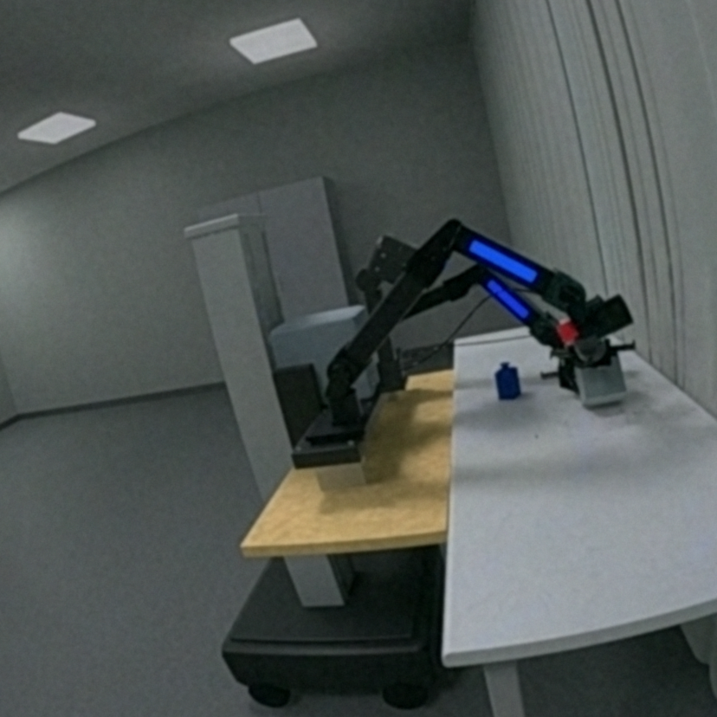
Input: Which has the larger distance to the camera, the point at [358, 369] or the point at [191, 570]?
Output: the point at [191, 570]
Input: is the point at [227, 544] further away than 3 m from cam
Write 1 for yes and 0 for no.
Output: 0
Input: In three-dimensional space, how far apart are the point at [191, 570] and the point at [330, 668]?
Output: 1.17 m
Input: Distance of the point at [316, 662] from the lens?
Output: 1.24 m
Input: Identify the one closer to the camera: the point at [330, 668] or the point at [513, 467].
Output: the point at [513, 467]
